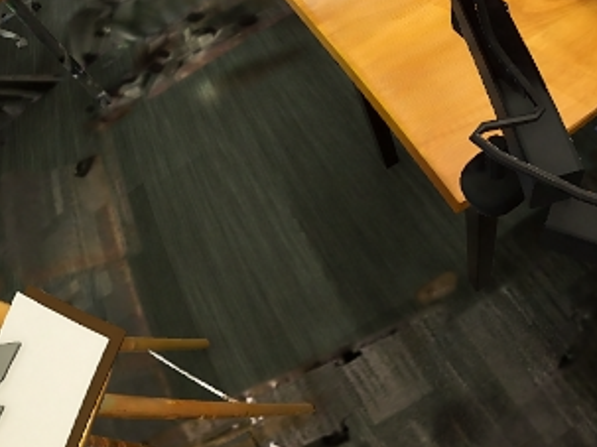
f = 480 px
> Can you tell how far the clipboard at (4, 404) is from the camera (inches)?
20.6 inches
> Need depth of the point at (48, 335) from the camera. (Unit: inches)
21.3 inches
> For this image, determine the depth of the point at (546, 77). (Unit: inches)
21.2 inches
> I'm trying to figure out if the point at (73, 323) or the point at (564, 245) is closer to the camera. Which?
the point at (564, 245)
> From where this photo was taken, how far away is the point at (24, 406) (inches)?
20.1 inches
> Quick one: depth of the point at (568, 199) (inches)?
7.8 inches
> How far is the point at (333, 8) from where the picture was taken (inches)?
28.0 inches
